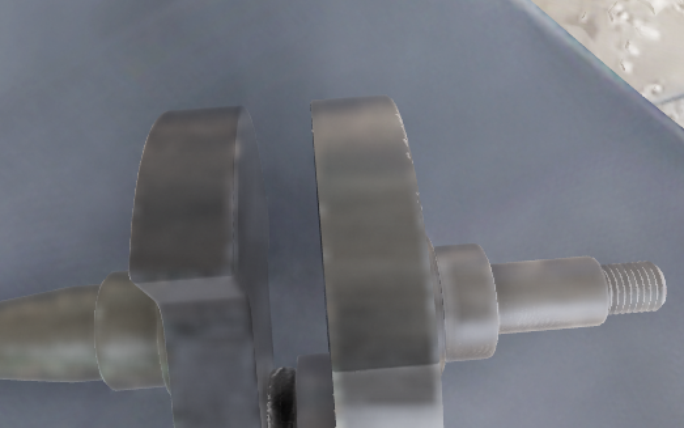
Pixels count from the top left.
If I'm looking through this camera, how far away is the metal crankshaft at pixel (449, 308) in cm? Roughly is fine. Tell me briefly.
That's 14 cm.

Is the spot at pixel (75, 89) more remote from the camera than the spot at pixel (381, 90)?
no

Taking depth into account, what's the distance between the spot at pixel (238, 30) and the metal crankshaft at pixel (449, 308) in cm? Roughly is fine. Tell me briefly.
roughly 11 cm

What's the depth of the spot at pixel (506, 276) in this frame in cm? Roughly is fine. Tell me briefly.
I'd say 15 cm.

How much extra distance from the camera does the spot at pixel (238, 30) have compared with the spot at pixel (385, 168) in cm? Roughly is fine. Tell me briefly.
It's 9 cm deeper.

Give me the range from the camera to the spot at pixel (461, 104). [cm] Roughly is fine. Tell me briefly.
22 cm.

